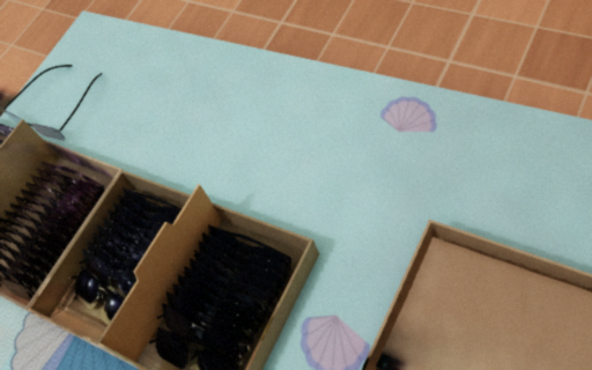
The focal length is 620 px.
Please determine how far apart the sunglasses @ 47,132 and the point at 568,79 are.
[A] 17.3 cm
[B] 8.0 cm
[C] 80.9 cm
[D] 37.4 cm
C
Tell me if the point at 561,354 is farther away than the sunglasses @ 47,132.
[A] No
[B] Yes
A
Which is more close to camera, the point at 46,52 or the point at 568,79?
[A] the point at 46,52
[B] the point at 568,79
B
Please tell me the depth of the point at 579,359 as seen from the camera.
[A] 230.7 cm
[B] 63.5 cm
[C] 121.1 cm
B
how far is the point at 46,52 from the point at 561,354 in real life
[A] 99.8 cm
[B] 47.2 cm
A
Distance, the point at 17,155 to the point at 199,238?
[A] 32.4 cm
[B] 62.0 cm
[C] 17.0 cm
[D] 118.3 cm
A
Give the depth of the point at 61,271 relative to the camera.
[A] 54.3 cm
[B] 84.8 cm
B
